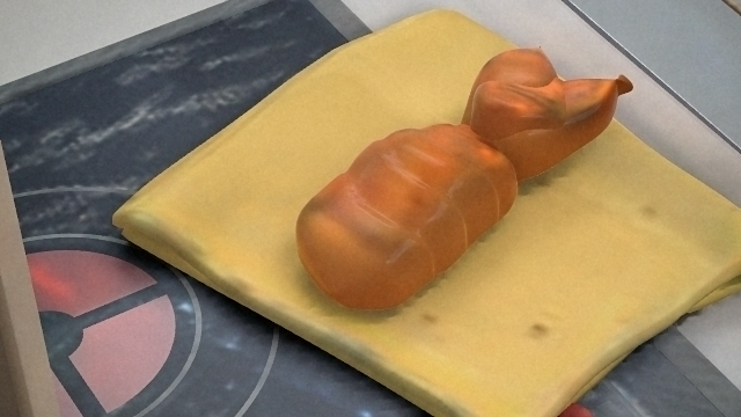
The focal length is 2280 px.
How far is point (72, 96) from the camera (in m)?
0.496
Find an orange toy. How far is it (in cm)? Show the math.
Pixel: (538, 118)
Edge pixels: (423, 127), (503, 217)
Size in the image = √((503 - 423)² + (217 - 127)²) = 120 px
Real size ≈ 2.4 cm
Depth = focal length · real size / size in the image = 2280 · 2.4 / 120 = 45.6 cm
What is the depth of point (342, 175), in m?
0.439
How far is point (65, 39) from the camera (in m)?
0.519
